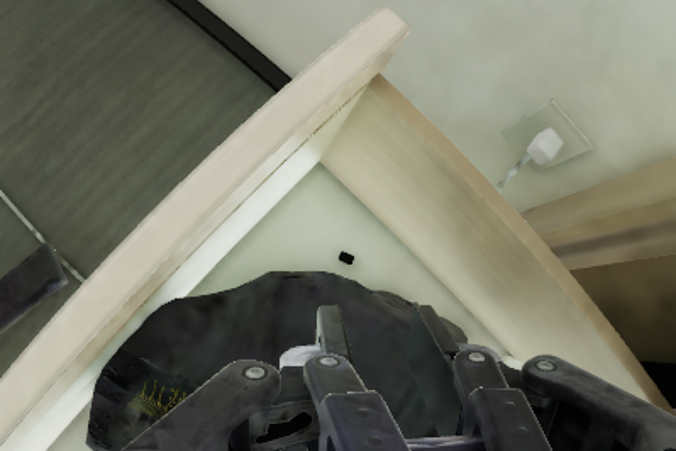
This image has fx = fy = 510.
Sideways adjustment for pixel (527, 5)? Around 0.20 m right.
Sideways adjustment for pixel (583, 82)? Around 0.27 m right.
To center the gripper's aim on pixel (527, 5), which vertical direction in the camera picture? Looks like up.
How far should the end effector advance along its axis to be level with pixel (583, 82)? 0.31 m forward.
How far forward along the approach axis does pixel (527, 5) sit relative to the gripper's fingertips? Still 0.31 m.
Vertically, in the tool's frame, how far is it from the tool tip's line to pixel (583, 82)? About 0.11 m up.
